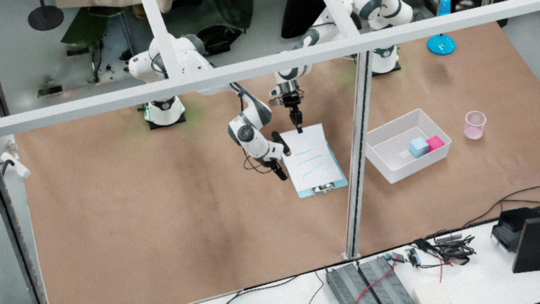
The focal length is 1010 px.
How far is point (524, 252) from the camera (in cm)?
378.2
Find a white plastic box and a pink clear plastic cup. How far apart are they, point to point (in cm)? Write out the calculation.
White plastic box: pixel (391, 159), depth: about 444.2 cm
Pink clear plastic cup: pixel (476, 117), depth: about 452.1 cm
Gap across the image: about 43.2 cm
Depth gap = 452.1 - 444.2 = 7.9 cm
Straight-line distance = sqrt(gap across the image^2 + depth gap^2) = sqrt(43.2^2 + 7.9^2) = 43.9 cm
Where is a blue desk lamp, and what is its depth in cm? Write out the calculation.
Position in the image: (441, 41)
Opposite edges: (428, 38), (454, 51)
Apparent size = sqrt((454 - 428)^2 + (51 - 38)^2) = 29 px
Physical size: about 13.9 cm
Depth = focal length * physical size / apparent size = 1010 * 13.9 / 29 = 484.1 cm
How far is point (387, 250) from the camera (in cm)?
416.5
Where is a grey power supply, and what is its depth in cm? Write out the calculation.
Position in the image: (344, 280)
Opposite edges: (333, 292), (360, 276)
Apparent size = sqrt((360 - 333)^2 + (292 - 276)^2) = 31 px
Physical size: about 12.5 cm
Depth = focal length * physical size / apparent size = 1010 * 12.5 / 31 = 407.3 cm
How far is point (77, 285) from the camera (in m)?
4.042
